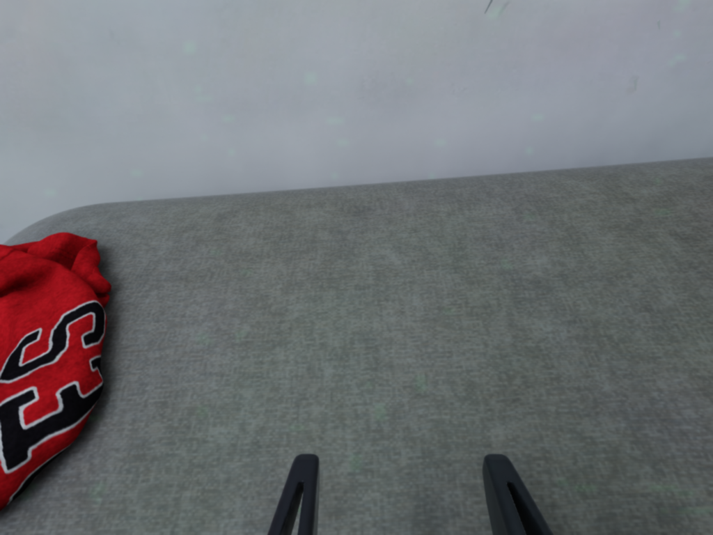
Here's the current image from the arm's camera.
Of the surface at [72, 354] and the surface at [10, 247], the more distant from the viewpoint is the surface at [10, 247].
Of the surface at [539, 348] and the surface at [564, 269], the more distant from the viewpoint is the surface at [564, 269].
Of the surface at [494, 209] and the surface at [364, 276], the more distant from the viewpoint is the surface at [494, 209].
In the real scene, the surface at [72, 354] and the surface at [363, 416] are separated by 0.16 meters, point to point.
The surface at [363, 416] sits 0.22 meters from the camera.
